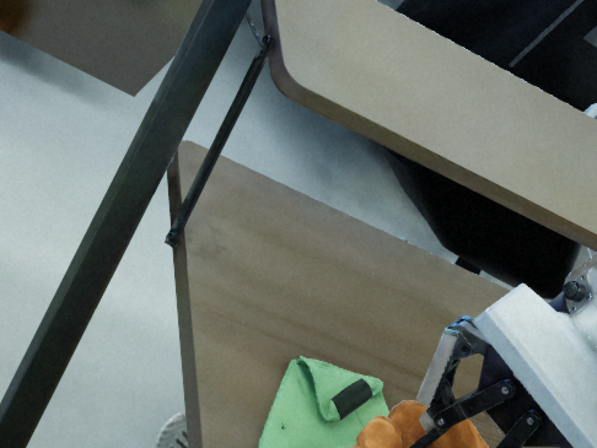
distance from camera to the spot at pixel (x=495, y=363)? Report lengths in feet. Answer in a sentence. -> The spot at pixel (x=495, y=363) sits about 4.8 feet away.
Is the camera closer to the spot at pixel (x=405, y=25) than to the spot at pixel (x=265, y=76)? -> yes
Tell me the distance from the viewpoint to the spot at pixel (x=209, y=139). Report lengths in feet. Answer in a sentence. -> That's 9.8 feet.
Along the viewing direction, how far away is the spot at pixel (x=12, y=215)? Report lengths in feet. Tell me briefly. -> Estimated at 8.6 feet.
Tell me the distance between the camera and the spot at pixel (x=43, y=194). Report lengths in feet. Answer in a sentence. -> It's roughly 8.8 feet from the lens.
In the actual world, the spot at pixel (x=265, y=76) is how far from the spot at pixel (x=495, y=363)? Report lengths in feet. Tell me briefly. -> Roughly 5.7 feet.
please estimate depth for the spot at pixel (x=63, y=120)
Report lengths in feet. Answer in a sentence. -> The depth is 9.2 feet.
how far is the spot at pixel (x=43, y=194) from the spot at pixel (x=209, y=139) in real life
Report lengths in feet. Tell me briefly. -> Around 1.1 feet.
